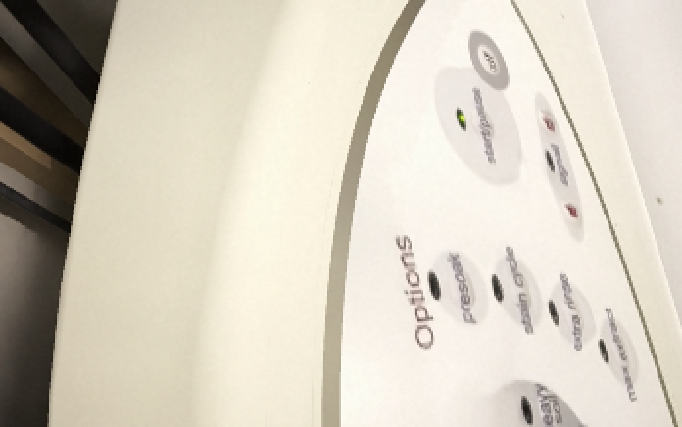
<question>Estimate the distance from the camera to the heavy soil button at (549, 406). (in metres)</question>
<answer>about 0.216 meters</answer>
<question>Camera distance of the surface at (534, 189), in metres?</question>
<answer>about 0.250 meters</answer>
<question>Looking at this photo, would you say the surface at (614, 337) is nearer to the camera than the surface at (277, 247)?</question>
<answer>no</answer>
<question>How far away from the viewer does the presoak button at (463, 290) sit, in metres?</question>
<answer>about 0.211 meters</answer>
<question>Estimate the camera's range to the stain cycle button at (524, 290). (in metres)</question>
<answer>about 0.227 meters</answer>
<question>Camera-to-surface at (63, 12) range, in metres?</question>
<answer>about 0.833 meters</answer>
